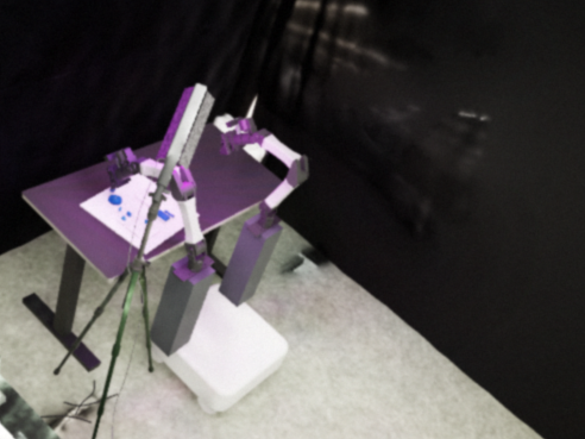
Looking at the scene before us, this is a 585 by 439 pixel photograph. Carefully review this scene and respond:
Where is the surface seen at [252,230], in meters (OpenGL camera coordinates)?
(-0.191, -0.051, -3.382)

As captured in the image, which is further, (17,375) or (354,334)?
(354,334)

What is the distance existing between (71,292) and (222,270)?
1.080 metres

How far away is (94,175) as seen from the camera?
10.856 ft

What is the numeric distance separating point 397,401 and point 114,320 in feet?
5.256

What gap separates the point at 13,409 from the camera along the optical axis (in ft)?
7.819

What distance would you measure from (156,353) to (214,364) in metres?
0.328

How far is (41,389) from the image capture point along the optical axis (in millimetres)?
3280

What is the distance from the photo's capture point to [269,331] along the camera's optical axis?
11.996 ft

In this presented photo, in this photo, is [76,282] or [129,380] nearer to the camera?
[76,282]

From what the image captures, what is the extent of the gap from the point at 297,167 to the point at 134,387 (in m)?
1.350

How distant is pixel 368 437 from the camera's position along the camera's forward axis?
367.1cm

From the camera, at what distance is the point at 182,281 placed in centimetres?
300.9

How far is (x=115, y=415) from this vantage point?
3305mm

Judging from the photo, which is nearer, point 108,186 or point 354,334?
point 108,186

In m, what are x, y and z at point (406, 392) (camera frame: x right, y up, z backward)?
(0.643, -0.976, -3.976)

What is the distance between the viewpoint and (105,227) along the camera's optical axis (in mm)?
3090
